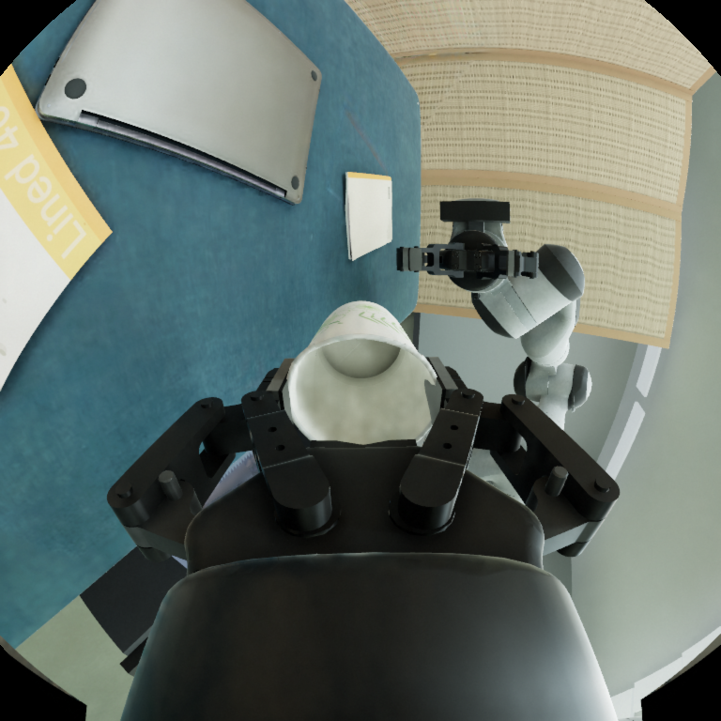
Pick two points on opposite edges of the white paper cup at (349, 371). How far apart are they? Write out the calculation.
Real size ~ 6.0 cm
Opposite edges: (290, 366), (436, 379)
Size in the image = sqrt((436 - 290)**2 + (379 - 366)**2) = 147 px
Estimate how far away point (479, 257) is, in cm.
29.7
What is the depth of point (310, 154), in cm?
35.1
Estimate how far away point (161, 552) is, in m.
0.066
